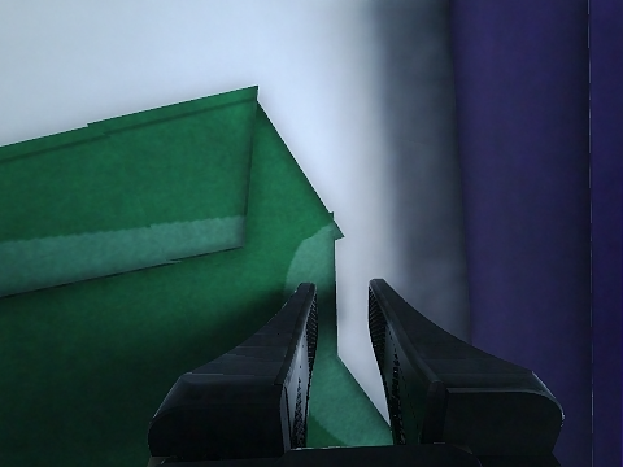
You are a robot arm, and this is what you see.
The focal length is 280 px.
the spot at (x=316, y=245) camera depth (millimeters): 132
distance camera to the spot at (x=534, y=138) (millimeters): 104
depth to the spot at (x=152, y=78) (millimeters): 119
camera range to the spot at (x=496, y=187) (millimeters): 125
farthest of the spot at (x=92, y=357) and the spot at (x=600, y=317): spot at (x=92, y=357)
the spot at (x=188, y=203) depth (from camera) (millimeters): 117
